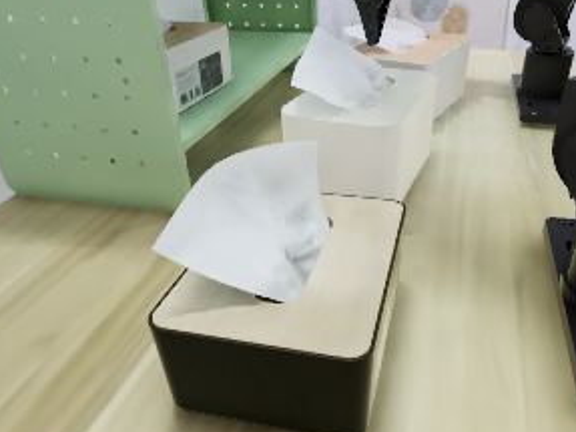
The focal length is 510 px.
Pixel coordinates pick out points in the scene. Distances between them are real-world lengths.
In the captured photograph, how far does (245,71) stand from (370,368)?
1.680 feet

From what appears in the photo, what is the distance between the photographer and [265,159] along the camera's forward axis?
32.0cm

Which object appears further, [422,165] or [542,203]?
[422,165]

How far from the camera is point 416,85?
0.51m

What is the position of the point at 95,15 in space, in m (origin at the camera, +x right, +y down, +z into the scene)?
(-0.147, -0.154, 0.418)

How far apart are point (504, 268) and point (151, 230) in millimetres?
305

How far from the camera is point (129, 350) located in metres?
0.34

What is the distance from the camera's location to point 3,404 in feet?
1.00

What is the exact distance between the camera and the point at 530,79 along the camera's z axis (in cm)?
67.5

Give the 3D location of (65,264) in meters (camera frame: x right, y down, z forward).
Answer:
(-0.179, 0.040, 0.430)

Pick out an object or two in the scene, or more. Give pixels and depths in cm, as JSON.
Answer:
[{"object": "white tissue", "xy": [326, 65], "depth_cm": 49.1}, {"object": "black tissue box", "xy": [243, 380], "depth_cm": 25.8}, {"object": "wooden box lid", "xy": [356, 256], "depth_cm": 30.0}]

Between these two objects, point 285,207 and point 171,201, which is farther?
point 171,201

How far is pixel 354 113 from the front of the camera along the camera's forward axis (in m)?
0.44

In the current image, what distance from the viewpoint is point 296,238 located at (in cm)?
31.9

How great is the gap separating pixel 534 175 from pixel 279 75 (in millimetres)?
508

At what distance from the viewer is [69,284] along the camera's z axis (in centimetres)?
40.5

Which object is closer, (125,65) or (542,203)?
(125,65)

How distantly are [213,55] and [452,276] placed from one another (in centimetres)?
36.1
